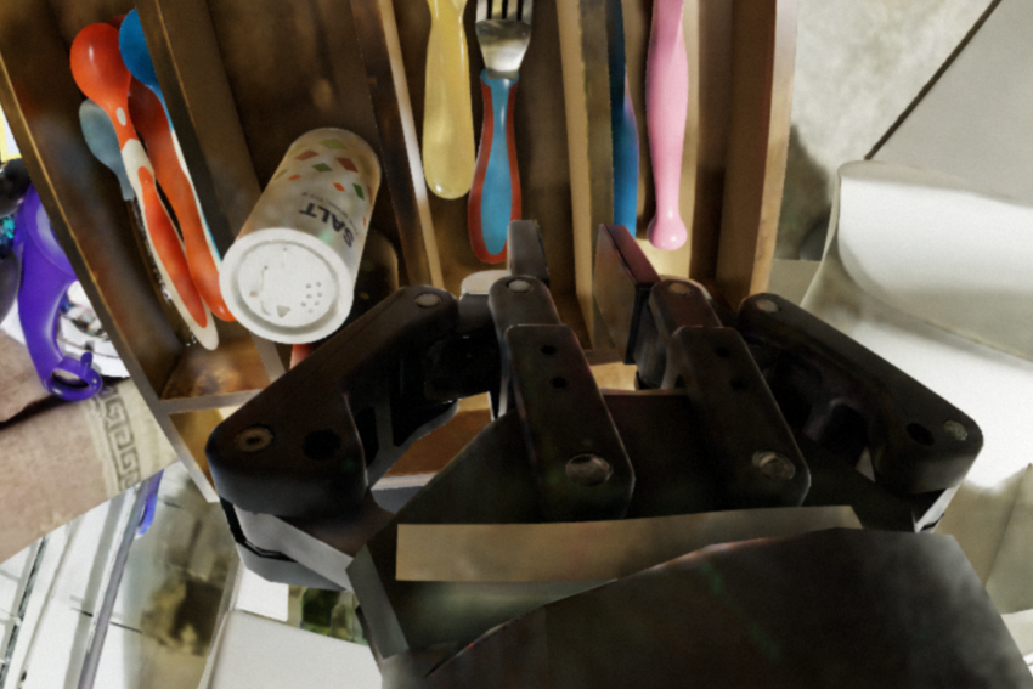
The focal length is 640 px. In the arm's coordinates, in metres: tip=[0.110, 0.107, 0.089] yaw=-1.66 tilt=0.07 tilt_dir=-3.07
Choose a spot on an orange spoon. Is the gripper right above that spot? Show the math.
Orange spoon: at (97, 45)
Where the gripper would land: (527, 141)
Gap right in the picture: about -0.164 m
Gap up in the picture: about 0.055 m
Picture right, in the arm's axes = (cos(yaw), sin(yaw)) = (cos(-1.66), sin(-1.66)) = (-0.089, -0.996)
Picture up, in the arm's axes = (-sin(yaw), cos(yaw)) = (0.996, -0.089)
Move = gap right * picture right + gap up * picture up = -0.164 * (-0.089, -0.996) + 0.055 * (0.996, -0.089) = (0.069, 0.158) m
Target = tip + move = (0.110, 0.107) + (0.069, 0.158) = (0.179, 0.265) m
Length of the move = sqrt(0.069^2 + 0.158^2) = 0.172 m
Lined up (within 0.02 m)? 0.172 >= 0.02, so no
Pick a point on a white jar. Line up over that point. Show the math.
White jar: at (321, 235)
Where the gripper would land: (527, 141)
Gap right in the picture: about -0.068 m
Gap up in the picture: about -0.001 m
Picture right, in the arm's axes = (cos(yaw), sin(yaw)) = (cos(-1.66), sin(-1.66)) = (-0.089, -0.996)
Picture up, in the arm's axes = (-sin(yaw), cos(yaw)) = (0.996, -0.089)
Move = gap right * picture right + gap up * picture up = -0.068 * (-0.089, -0.996) + (-0.001) * (0.996, -0.089) = (0.005, 0.068) m
Target = tip + move = (0.110, 0.107) + (0.005, 0.068) = (0.115, 0.175) m
Length of the move = sqrt(0.005^2 + 0.068^2) = 0.068 m
Lined up before the move (within 0.02 m)? 0.068 >= 0.02, so no
